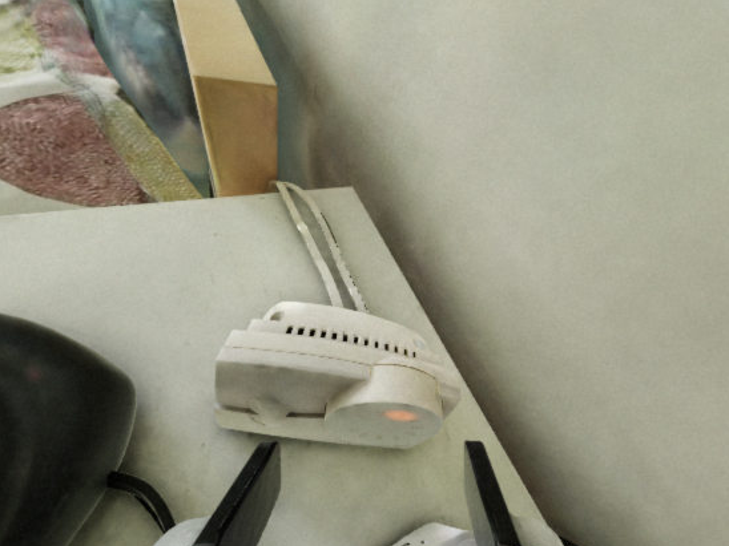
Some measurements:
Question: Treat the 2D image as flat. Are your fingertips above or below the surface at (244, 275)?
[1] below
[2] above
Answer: 1

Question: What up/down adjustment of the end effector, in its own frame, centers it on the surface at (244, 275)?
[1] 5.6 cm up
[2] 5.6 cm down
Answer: 1

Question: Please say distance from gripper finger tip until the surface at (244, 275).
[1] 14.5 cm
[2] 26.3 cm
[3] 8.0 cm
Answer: 1

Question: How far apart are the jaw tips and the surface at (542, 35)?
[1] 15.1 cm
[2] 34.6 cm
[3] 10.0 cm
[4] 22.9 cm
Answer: 4

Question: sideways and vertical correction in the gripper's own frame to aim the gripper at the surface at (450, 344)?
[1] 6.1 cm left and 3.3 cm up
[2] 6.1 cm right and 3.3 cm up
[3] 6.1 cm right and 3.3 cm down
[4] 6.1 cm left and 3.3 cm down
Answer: 3

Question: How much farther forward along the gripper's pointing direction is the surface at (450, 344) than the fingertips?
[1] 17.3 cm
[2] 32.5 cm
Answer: 1

